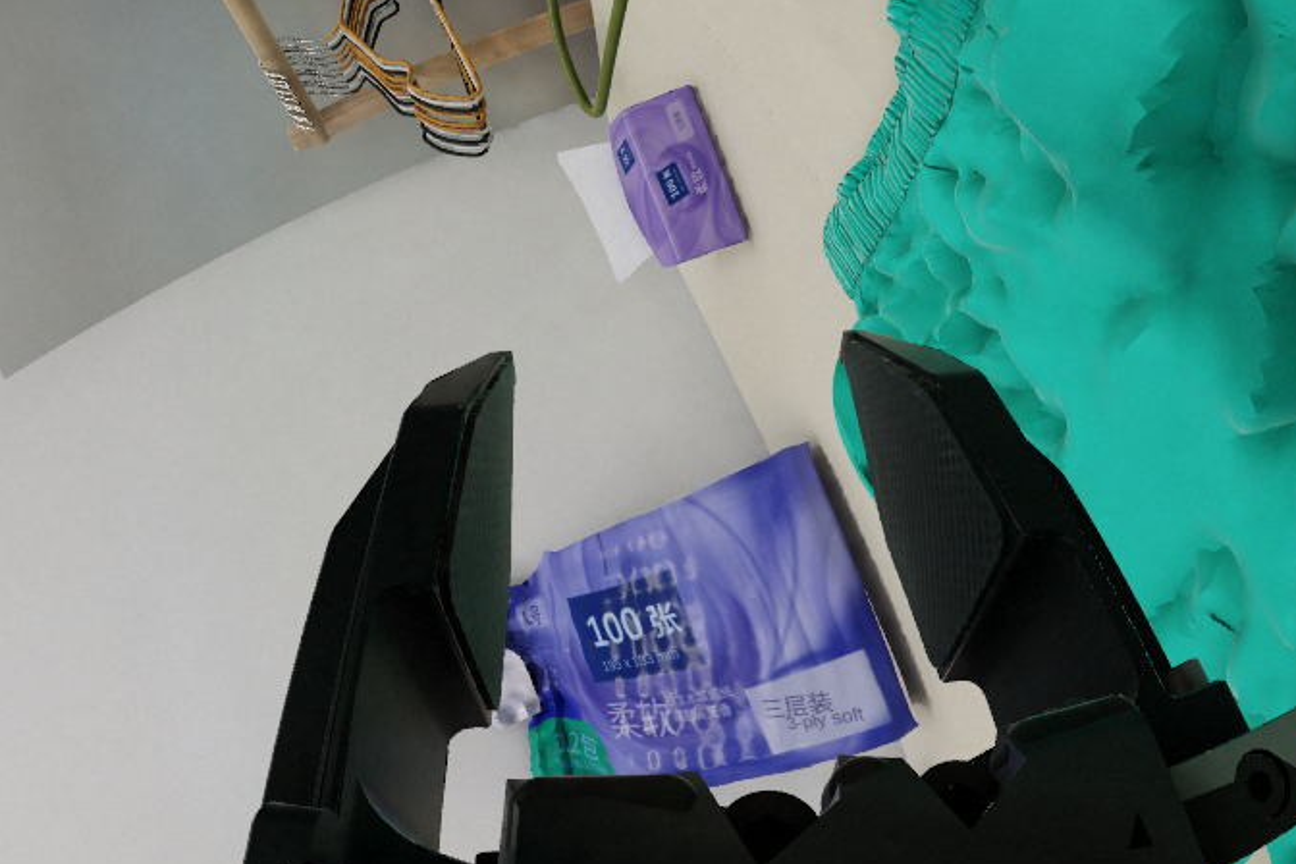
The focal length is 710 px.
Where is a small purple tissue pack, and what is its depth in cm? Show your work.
Position in the image: (674, 189)
Endpoints: (620, 111), (679, 263)
Size in pixels = √((679 - 620)² + (263 - 111)²) = 163 px
Physical size ≈ 11.7 cm
Distance = focal length · physical size / size in pixels = 710 · 11.7 / 163 = 51.0 cm
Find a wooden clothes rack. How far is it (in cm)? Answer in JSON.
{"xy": [371, 99], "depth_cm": 68.1}
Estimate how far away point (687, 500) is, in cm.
54.3
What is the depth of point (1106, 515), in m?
0.19
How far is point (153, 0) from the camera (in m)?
0.74
